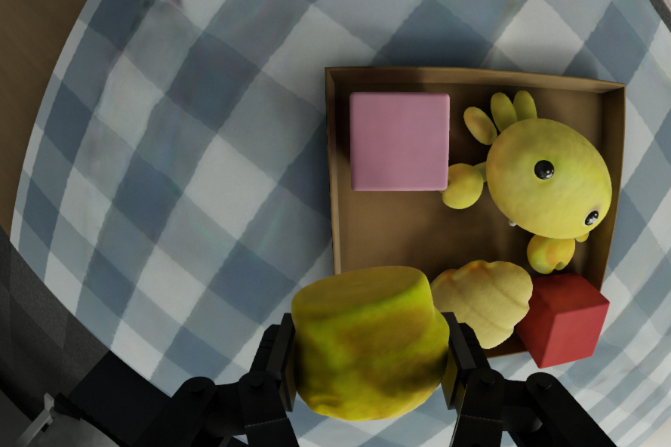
distance, fingertips to the pink block seen at [419, 134]	95 mm
Wrist-cam up/down from the gripper axis toward the yellow crab toy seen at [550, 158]	up
L/R of the red block seen at [554, 315] w.r.t. gripper	right
lateral move to align with the yellow crab toy	right by 97 mm
tool tip to the red block seen at [554, 315] along axis	45 mm
